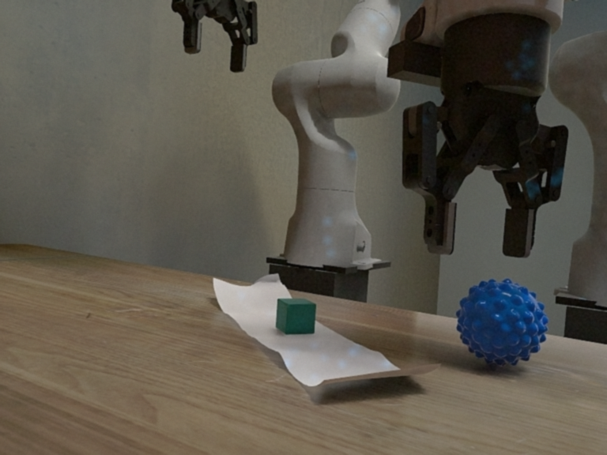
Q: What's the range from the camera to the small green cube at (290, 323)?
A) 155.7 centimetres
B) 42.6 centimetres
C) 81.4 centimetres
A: B
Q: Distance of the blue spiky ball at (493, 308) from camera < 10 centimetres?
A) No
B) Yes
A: A
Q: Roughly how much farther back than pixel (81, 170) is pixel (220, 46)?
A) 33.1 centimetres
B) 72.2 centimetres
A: A
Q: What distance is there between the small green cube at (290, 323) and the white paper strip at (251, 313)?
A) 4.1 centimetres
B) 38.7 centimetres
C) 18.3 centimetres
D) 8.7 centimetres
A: D
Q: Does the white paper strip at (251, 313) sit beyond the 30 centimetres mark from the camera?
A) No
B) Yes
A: B
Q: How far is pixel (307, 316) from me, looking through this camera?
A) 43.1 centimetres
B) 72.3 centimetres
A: A
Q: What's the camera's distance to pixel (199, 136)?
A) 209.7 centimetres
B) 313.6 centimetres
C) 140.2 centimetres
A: C
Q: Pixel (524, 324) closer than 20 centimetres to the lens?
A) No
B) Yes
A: A
